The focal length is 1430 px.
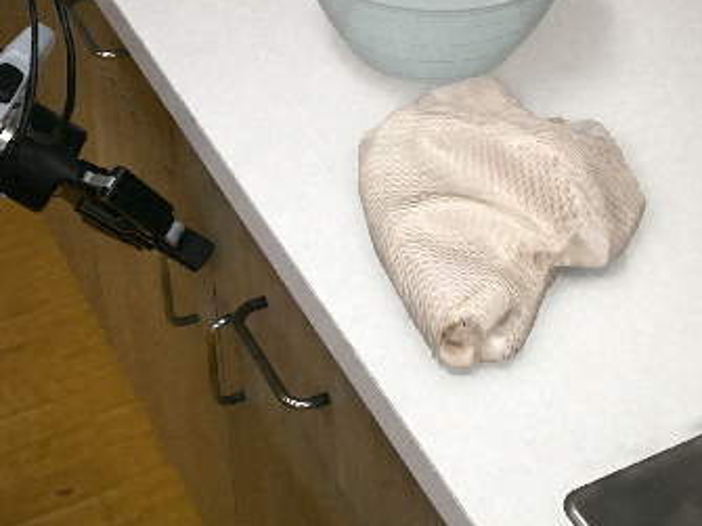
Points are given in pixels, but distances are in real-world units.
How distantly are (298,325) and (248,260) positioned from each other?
8.6 cm

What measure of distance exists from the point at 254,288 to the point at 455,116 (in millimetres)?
223

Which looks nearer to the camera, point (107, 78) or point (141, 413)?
point (107, 78)

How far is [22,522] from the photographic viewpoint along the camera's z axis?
1.787 m

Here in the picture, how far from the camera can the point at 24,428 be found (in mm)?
1896

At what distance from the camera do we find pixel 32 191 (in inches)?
41.86

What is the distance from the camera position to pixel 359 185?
914 mm

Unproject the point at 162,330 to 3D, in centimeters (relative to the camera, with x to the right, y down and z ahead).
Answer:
(-20.0, 7.1, 151.1)

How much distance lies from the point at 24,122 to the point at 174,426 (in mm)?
779

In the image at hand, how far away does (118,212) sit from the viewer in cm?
108.2

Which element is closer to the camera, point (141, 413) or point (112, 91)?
point (112, 91)

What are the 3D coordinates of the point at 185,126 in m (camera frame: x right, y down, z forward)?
(-0.118, -0.097, 1.016)

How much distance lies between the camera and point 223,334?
4.150 ft

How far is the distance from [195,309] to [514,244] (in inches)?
21.46

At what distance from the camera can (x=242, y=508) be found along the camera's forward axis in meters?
1.434

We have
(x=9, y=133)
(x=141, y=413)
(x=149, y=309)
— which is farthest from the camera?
(x=141, y=413)

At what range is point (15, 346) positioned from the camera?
2002 mm
